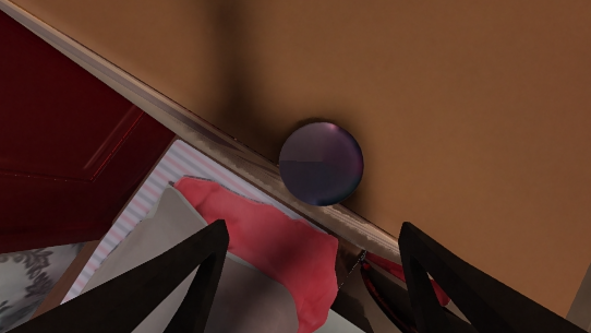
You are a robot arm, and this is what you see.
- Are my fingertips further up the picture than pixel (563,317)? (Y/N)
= Y
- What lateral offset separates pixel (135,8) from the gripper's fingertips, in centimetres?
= left 13.8
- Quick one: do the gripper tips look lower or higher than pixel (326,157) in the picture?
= lower
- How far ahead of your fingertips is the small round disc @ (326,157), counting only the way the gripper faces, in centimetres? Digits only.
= 4.9
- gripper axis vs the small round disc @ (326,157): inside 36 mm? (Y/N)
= Y
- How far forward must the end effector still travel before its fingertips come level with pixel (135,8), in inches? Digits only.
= 5.2
